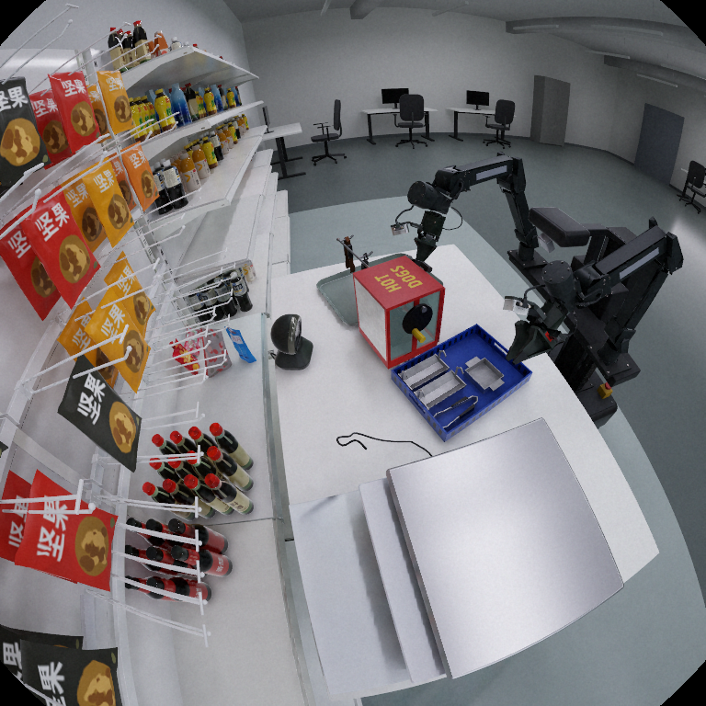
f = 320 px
Answer this for the image: the black domed gadget at pixel (297, 356) closer to the camera than the warmer at pixel (402, 313)? no
In three-dimensional space, how far apart are the black domed gadget at pixel (297, 356) and the bottle at pixel (244, 502)? about 41.4 cm
depth from camera for the bottle at pixel (244, 502) about 75.3 cm
Tell me the distance from the viewpoint to the weighing scale at pixel (539, 564). about 28.4 cm
Pixel (188, 217) — depth? about 107.1 cm
Is pixel (606, 489) more remote from the camera than pixel (620, 234)? no
Compute the norm of the vector from pixel (606, 489) to the warmer at pixel (402, 313). about 60.5 cm
